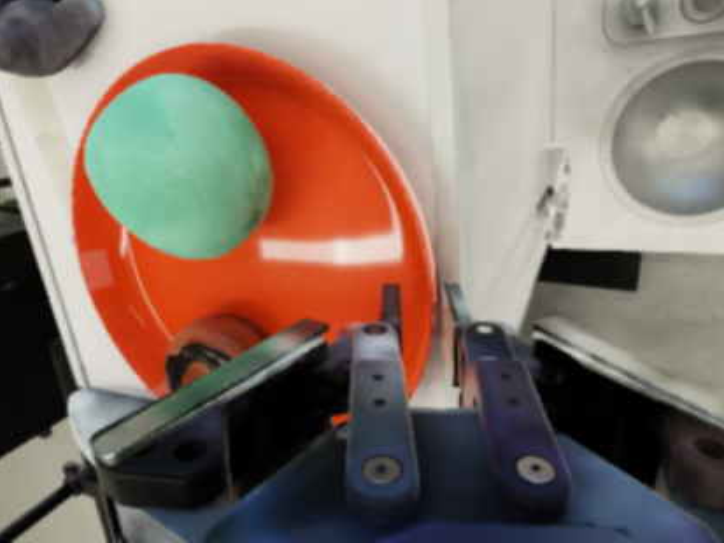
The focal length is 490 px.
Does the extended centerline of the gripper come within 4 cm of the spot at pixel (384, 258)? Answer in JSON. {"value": true}
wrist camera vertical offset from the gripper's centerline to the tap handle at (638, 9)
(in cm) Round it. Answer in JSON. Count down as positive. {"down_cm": -14}
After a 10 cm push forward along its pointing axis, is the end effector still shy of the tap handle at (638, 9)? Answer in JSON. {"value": true}
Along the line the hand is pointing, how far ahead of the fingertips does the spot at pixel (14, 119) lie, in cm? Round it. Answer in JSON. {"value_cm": 10}
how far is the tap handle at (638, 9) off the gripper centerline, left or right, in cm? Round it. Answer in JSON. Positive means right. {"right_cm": 19}
